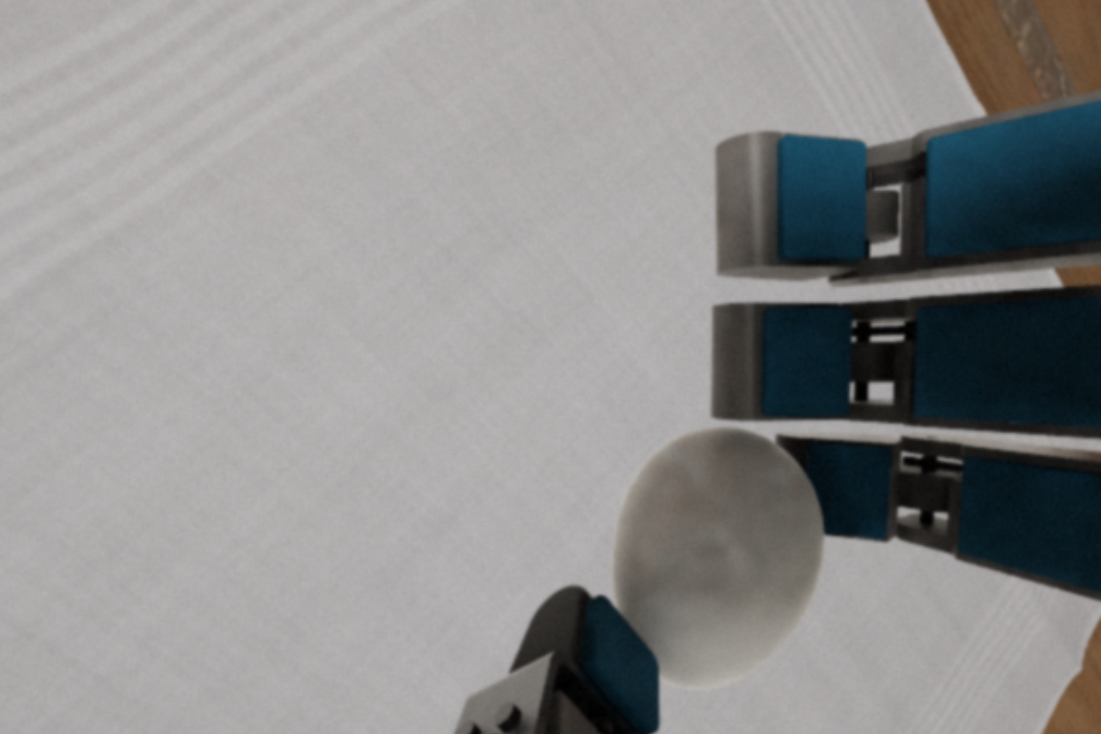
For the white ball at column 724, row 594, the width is 2 in.
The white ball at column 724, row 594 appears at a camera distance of 4 in.
